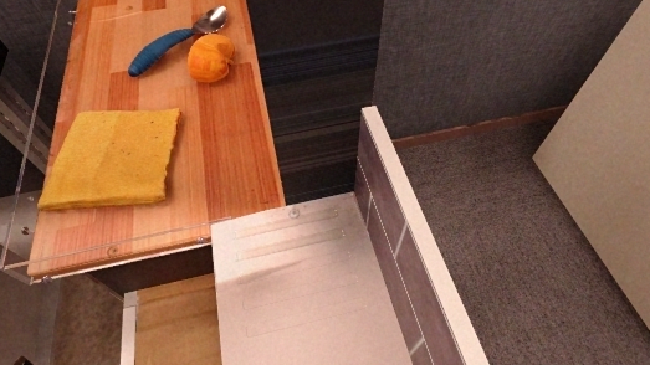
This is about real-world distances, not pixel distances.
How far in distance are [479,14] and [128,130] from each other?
2.169 feet

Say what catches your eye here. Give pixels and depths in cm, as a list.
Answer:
- yellow cloth (90,150): 35.5 cm
- orange toy pumpkin (215,65): 40.0 cm
- spoon (213,19): 47.1 cm

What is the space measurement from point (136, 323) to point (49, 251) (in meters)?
0.099

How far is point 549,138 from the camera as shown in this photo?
876 mm

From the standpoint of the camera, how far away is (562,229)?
0.897 m

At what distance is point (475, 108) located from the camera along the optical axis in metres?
0.975

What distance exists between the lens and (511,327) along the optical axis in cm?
78.1

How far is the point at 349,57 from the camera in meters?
0.200

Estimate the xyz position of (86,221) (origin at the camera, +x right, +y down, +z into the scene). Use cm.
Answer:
(-19.8, 3.2, 32.3)

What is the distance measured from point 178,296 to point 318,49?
282 millimetres

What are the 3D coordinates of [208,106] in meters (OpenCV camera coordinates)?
(-0.118, -0.078, 0.394)

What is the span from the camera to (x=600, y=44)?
2.916ft

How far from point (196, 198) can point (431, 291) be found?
0.225m

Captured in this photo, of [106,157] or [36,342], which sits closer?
[106,157]

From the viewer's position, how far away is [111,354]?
76.2 cm

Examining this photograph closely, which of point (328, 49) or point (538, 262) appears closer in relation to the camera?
point (328, 49)

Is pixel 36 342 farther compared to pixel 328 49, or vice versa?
pixel 36 342

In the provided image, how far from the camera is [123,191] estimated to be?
1.068 feet
